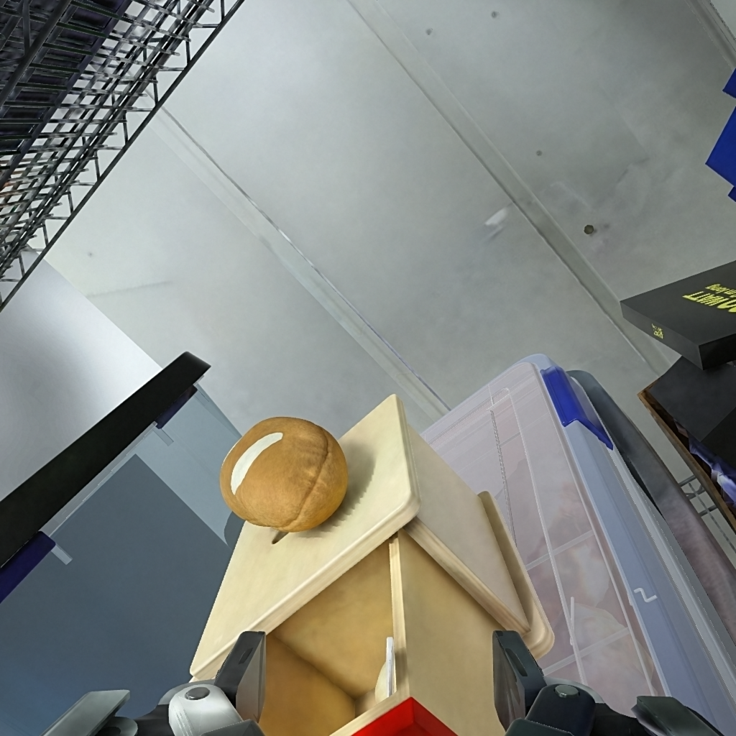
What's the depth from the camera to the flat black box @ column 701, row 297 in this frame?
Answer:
22.9 in
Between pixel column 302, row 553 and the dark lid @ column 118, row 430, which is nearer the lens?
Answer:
Pixel column 302, row 553
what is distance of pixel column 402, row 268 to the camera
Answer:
50.9 in
